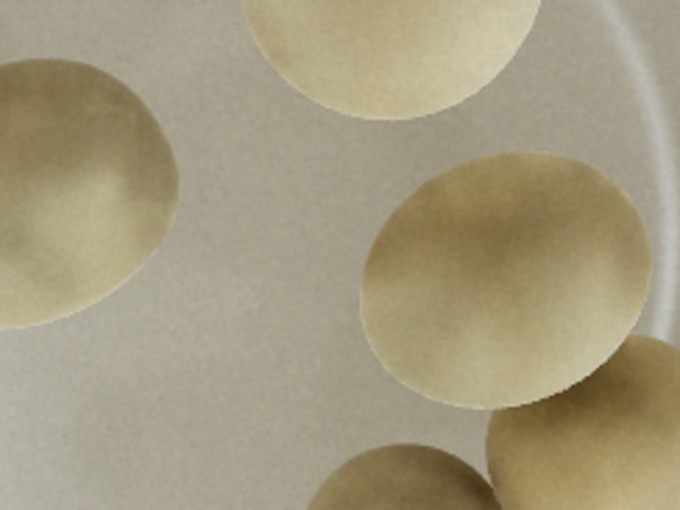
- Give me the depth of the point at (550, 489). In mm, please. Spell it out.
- One hundred eighty-three millimetres.
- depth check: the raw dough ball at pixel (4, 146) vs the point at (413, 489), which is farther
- The point at (413, 489).
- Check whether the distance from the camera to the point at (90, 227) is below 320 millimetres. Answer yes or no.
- Yes.
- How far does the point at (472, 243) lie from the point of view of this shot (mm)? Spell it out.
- One hundred sixty-five millimetres.
